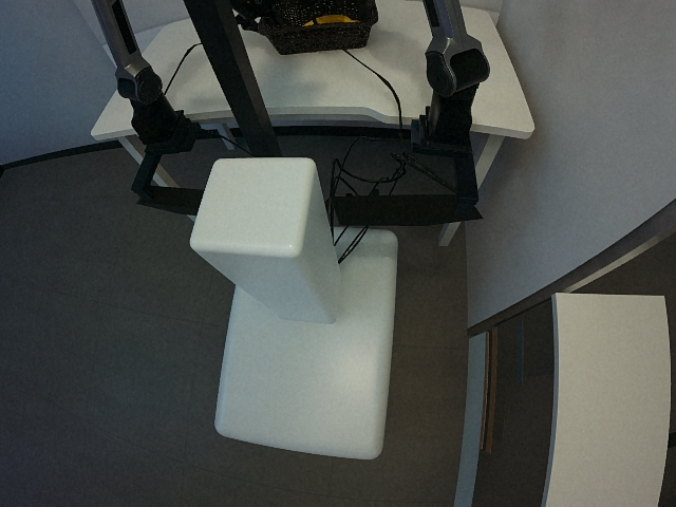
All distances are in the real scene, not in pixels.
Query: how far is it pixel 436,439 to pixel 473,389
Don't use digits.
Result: two hundred thirty-nine millimetres
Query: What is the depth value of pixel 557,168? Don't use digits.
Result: six hundred four millimetres
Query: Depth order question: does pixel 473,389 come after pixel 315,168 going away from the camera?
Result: yep
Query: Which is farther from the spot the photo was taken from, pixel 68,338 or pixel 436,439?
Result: pixel 68,338
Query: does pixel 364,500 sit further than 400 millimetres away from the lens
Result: yep
